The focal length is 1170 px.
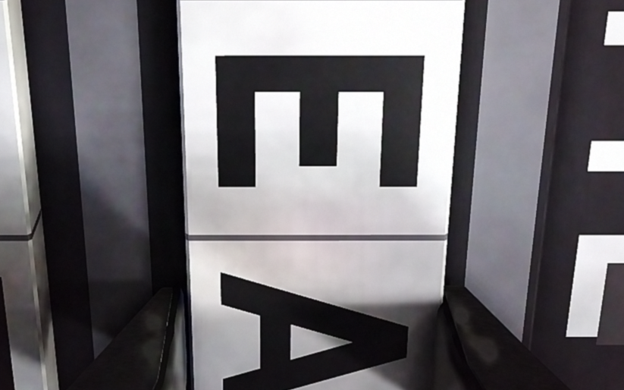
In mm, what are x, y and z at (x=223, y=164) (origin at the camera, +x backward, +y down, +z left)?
(-99, -3, 8)

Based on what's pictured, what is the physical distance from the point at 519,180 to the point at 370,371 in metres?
0.022

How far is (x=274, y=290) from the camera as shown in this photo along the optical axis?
105 mm

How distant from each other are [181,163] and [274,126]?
0.011m

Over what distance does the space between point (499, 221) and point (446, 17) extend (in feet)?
0.076

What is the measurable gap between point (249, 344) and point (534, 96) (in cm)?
3.4

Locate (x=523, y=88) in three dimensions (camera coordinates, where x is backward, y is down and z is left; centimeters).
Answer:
(-10.2, -0.9, -1.8)

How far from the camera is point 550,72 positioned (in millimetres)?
101

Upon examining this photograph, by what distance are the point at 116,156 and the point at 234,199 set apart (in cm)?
1.2

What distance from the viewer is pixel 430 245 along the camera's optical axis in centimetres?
10.3

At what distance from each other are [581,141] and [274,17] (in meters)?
0.035

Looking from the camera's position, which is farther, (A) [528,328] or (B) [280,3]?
(A) [528,328]

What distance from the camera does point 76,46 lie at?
0.099 meters

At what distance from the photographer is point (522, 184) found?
106mm

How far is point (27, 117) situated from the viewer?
0.100 meters

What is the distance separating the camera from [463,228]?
0.355 feet

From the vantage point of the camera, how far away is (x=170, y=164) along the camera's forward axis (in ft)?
0.342

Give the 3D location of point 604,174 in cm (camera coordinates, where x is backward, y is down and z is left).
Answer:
(-11.3, -0.2, -2.8)

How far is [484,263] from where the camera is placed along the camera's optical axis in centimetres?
11.0
